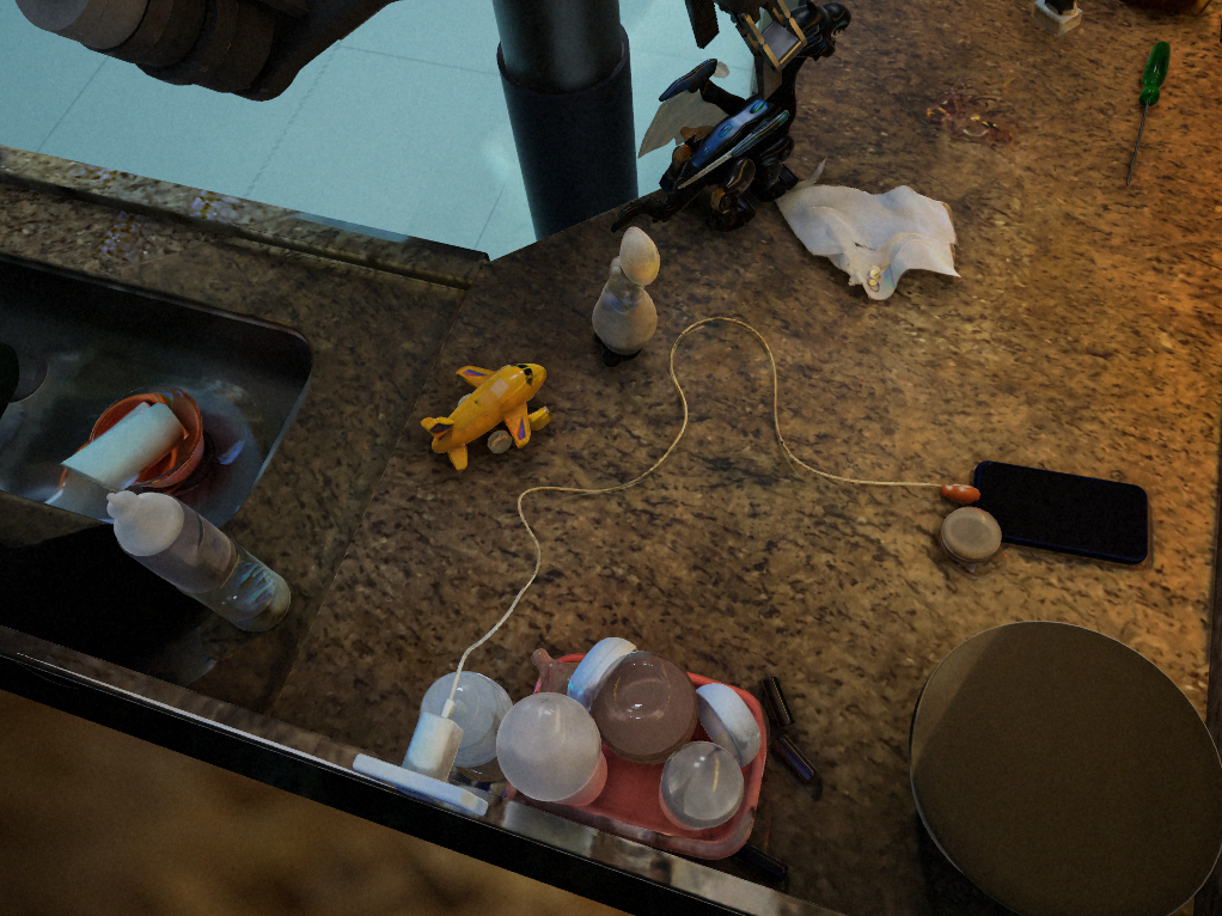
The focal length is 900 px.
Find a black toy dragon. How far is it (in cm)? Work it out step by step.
Position in the image: (725, 133)
Edges: (662, 94), (794, 143)
Apparent size = √((794 − 662)² + (143 − 94)²) = 141 px
True size ≈ 14.9 cm
Distance from the camera = focal length × true size ÷ apparent size = 900 × 14.9 ÷ 141 = 95.1 cm
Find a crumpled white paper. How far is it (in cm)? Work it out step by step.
Position in the image: (832, 223)
Edges: (784, 194), (958, 274)
Apparent size = √((958 − 784)² + (274 − 194)²) = 192 px
True size ≈ 20.3 cm
Distance from the camera = focal length × true size ÷ apparent size = 900 × 20.3 ÷ 192 = 95.2 cm
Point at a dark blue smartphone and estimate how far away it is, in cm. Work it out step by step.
Position in the image: (1101, 525)
Edges: (978, 499), (1147, 527)
Apparent size = √((1147 − 978)² + (527 − 499)²) = 171 px
True size ≈ 14.4 cm
Distance from the camera = focal length × true size ÷ apparent size = 900 × 14.4 ÷ 171 = 75.8 cm
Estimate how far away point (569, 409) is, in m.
0.89
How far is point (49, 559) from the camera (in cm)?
85.9
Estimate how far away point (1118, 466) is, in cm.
82.3
